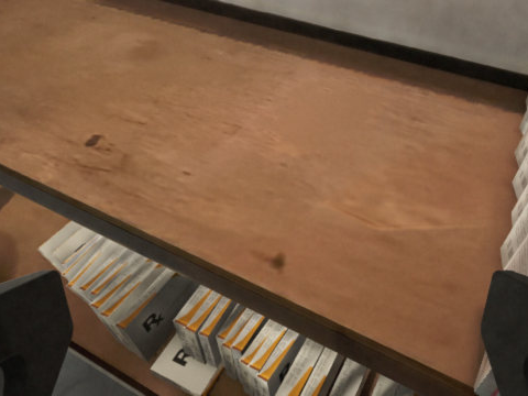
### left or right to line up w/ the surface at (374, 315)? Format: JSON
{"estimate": "right"}

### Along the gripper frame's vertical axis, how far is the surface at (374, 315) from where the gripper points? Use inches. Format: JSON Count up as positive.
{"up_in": -4.7}

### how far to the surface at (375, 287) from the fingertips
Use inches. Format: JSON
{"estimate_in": 7.9}

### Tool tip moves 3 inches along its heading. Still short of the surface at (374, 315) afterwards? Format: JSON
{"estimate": true}

